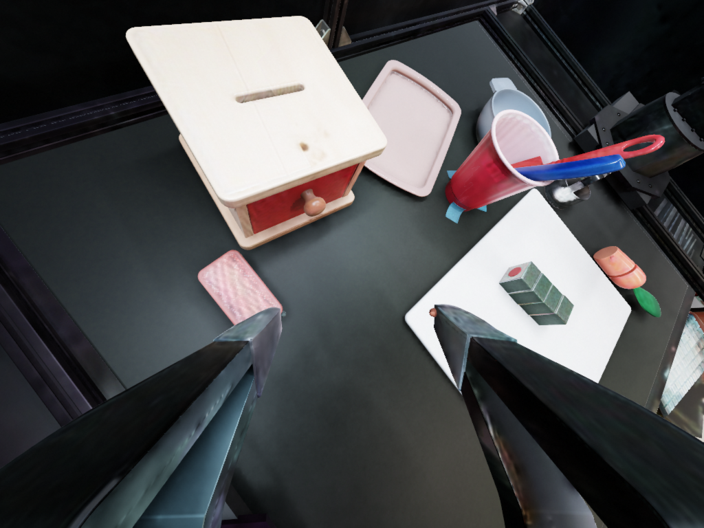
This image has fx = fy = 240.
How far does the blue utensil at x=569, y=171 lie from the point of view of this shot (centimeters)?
24.3

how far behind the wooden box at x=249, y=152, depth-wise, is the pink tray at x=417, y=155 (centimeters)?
19.4

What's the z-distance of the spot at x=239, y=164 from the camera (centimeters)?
17.0

